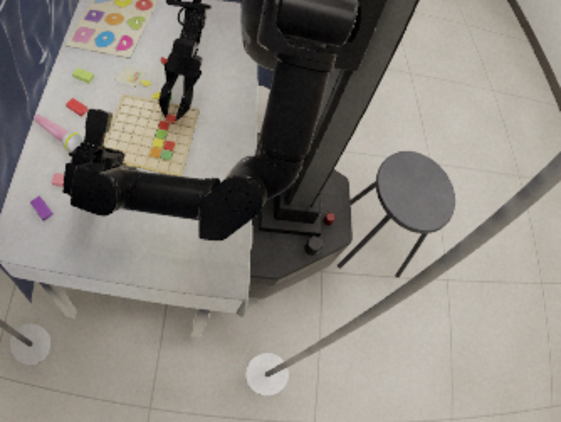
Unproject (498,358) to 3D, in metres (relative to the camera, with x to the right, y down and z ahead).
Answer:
(1.004, 0.659, 1.898)

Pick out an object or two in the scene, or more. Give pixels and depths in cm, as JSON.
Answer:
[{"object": "shape puzzle board", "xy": [110, 22], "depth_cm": 128.7}]

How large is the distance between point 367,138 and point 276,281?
1015mm

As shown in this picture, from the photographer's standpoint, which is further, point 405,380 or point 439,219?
point 405,380

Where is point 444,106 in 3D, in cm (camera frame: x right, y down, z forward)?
(94.6, -54.7, 249.7)

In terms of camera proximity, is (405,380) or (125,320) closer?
(125,320)

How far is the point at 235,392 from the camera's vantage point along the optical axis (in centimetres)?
161.4

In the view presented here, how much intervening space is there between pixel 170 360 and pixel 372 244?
0.96 m

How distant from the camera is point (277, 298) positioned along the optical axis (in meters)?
1.81

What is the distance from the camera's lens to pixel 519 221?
2.26 metres

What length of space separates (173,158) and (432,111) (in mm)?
1780

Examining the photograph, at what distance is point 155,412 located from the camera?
151.3 centimetres

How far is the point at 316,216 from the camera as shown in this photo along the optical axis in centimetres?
156.6

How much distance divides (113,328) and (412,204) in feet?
3.77

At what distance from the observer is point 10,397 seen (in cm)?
139.1

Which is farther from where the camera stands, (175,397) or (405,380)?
(405,380)

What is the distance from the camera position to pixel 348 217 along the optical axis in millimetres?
1696

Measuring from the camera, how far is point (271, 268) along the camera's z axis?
154.4 cm
